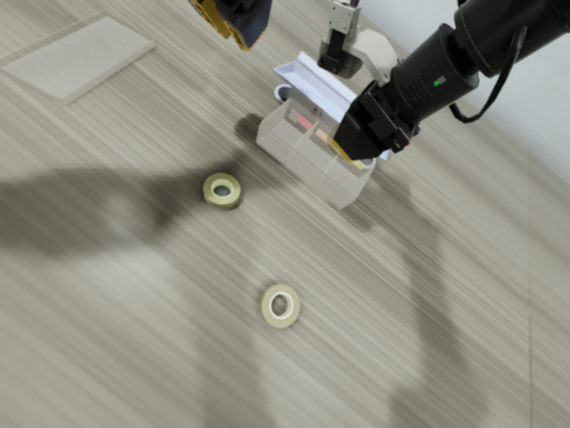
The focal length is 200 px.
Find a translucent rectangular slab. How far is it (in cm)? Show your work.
Position in the image: (109, 51)
Endpoints: (25, 84), (141, 31)
Apparent span = √((141 - 25)² + (84 - 31)²) = 128 px
Physical span ≈ 21.7 cm
Depth = focal length · physical span / apparent span = 200 · 21.7 / 128 = 33.9 cm
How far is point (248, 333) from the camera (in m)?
0.27
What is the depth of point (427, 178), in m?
0.51
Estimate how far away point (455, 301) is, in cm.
39.5
